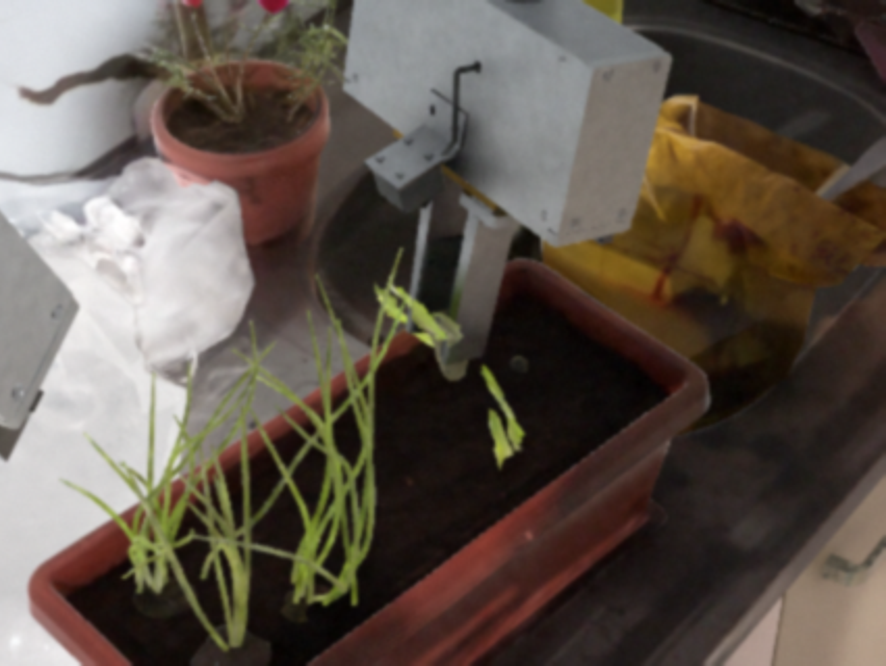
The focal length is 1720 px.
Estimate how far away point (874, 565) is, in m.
1.01
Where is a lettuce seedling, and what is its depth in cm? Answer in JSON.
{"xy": [437, 331], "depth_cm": 82.3}
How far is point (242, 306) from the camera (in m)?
1.06
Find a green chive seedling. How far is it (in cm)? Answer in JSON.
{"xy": [325, 594], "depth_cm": 78.7}
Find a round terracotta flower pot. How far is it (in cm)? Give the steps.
Position in the image: (229, 105)
Endpoints: (152, 131), (330, 131)
Size in the image = 330 - 152 = 178 px
Real size: about 11.3 cm
Depth = focal length * real size / size in the image = 1720 * 11.3 / 178 = 109.2 cm
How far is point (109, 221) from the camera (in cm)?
108.4
